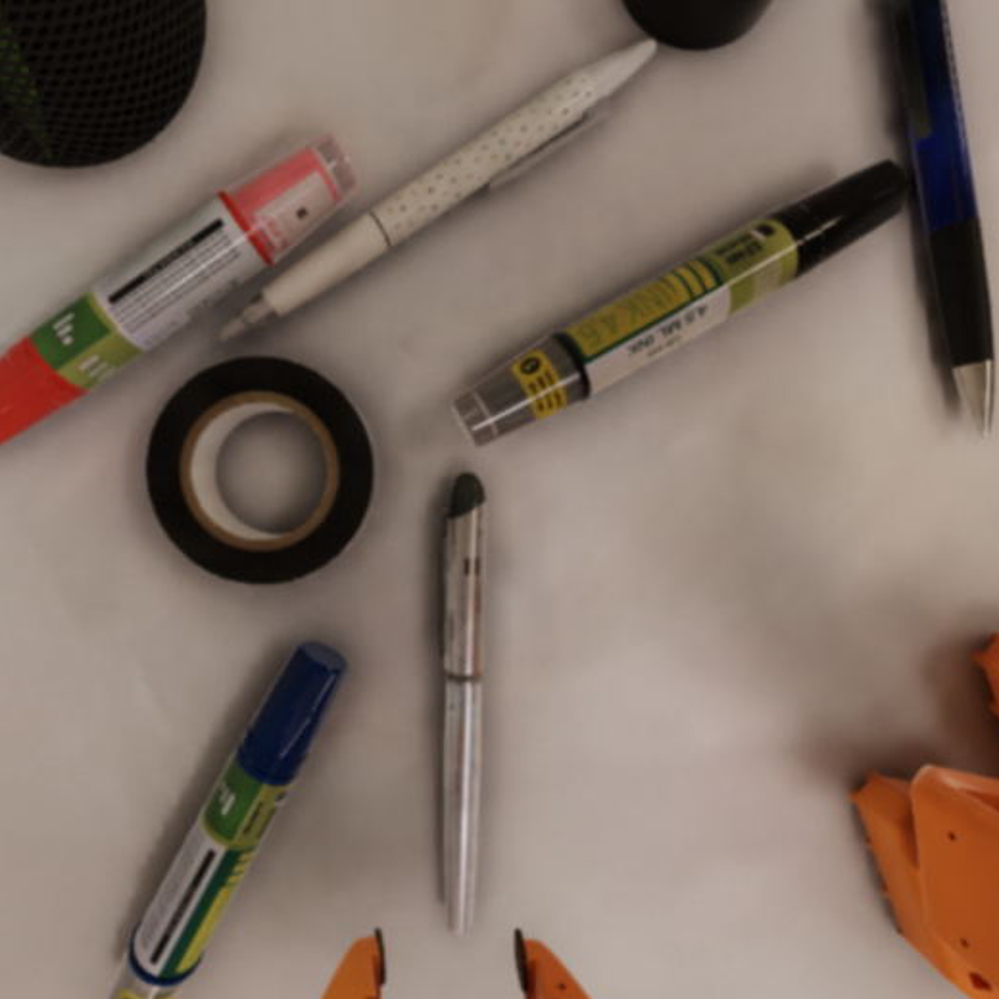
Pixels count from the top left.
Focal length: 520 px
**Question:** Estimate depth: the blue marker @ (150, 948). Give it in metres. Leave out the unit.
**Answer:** 0.143

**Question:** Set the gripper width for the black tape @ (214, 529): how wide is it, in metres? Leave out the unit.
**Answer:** 0.062

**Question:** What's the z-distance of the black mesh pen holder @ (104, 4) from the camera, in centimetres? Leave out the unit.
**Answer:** 14.8

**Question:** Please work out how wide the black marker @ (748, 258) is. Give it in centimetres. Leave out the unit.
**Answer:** 1.9

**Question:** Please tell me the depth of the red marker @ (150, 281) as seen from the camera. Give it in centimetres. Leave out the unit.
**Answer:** 13.5

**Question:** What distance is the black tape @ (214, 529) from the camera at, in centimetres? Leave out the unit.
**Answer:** 14.1

